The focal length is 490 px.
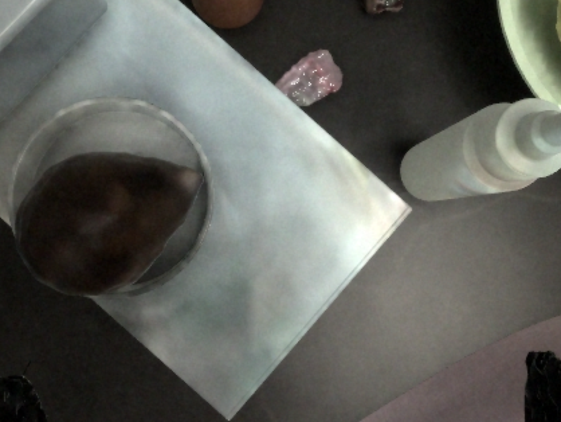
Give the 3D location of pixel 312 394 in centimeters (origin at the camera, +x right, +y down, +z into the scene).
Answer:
(1.9, 10.8, 29.0)

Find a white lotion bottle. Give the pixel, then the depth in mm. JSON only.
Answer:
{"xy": [518, 153], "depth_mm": 168}

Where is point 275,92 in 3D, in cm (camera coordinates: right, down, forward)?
(-0.2, -4.3, 17.6)

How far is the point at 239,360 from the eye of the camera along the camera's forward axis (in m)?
0.174

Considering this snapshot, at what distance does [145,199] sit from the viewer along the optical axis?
0.139 m

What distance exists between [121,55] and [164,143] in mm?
36

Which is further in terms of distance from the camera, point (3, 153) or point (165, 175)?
point (3, 153)

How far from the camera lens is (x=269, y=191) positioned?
0.175 m

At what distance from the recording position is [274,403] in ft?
0.951

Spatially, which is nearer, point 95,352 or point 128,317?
point 128,317

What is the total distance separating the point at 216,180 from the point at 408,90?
0.553ft

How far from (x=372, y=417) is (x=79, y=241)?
8.77 inches

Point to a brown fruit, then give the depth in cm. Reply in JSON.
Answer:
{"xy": [130, 217], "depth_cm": 13.5}

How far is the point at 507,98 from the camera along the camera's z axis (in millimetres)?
294

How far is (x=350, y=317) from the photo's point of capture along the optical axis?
291mm

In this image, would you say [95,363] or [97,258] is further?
[95,363]

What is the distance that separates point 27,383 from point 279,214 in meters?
0.100

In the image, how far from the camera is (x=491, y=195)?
293 mm

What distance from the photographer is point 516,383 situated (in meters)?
0.277
